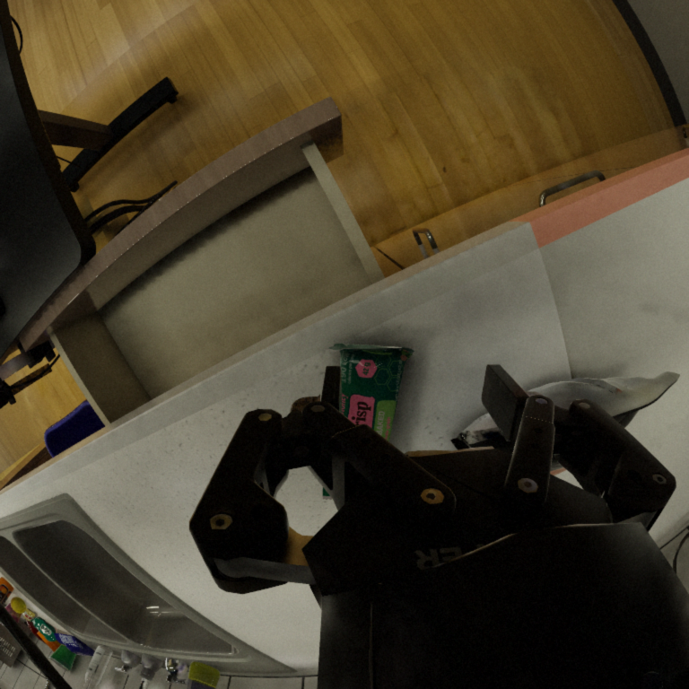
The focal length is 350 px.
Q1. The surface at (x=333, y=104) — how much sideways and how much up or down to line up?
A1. left: 2 inches, up: 7 inches

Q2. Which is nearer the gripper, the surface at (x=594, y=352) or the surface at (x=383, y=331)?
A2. the surface at (x=383, y=331)

